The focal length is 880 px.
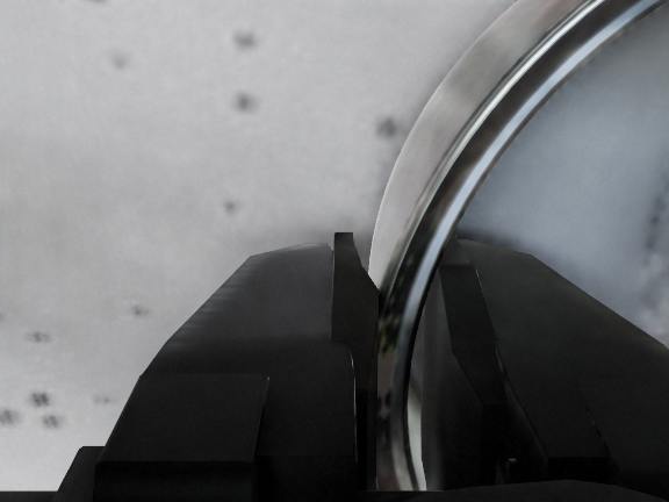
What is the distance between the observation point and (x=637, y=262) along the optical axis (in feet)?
0.389

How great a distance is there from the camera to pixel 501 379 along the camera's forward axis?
6.6cm

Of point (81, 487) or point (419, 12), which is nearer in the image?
point (81, 487)

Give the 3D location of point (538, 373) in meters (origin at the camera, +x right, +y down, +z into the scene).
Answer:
(0.015, 0.009, 0.064)

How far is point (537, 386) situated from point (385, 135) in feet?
0.202

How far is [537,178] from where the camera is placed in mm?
111

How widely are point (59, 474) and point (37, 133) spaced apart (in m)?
0.054

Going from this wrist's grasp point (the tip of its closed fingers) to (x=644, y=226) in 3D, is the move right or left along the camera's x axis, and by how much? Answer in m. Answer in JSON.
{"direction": "right", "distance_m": 0.035}

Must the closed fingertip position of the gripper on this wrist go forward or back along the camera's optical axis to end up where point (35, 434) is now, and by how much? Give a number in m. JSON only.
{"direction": "forward", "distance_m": 0.027}

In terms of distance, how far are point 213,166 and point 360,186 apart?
20 millimetres

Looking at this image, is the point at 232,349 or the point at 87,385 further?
the point at 87,385

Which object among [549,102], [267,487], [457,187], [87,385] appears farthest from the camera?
[87,385]

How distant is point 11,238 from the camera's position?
0.381ft

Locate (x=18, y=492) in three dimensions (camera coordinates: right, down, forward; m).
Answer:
(-0.024, 0.018, 0.066)

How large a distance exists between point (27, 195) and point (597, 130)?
0.073m

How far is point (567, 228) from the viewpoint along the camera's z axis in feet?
0.376

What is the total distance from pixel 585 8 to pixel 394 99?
0.147 feet

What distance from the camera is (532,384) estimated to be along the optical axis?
63 millimetres

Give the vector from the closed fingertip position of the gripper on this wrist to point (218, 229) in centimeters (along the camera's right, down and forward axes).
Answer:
(-2.2, -1.2, 1.8)

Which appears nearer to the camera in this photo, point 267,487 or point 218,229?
point 267,487

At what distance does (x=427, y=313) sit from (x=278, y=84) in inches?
1.52

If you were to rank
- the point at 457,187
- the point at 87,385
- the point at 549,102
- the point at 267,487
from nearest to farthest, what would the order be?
the point at 267,487, the point at 457,187, the point at 549,102, the point at 87,385

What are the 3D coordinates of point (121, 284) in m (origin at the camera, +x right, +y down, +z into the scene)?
(-0.029, 0.005, 0.121)

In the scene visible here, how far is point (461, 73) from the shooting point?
0.316 feet

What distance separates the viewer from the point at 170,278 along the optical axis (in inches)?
4.81

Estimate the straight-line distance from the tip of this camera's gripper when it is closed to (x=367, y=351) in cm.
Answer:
3.3

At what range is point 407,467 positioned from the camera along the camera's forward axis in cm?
9.3
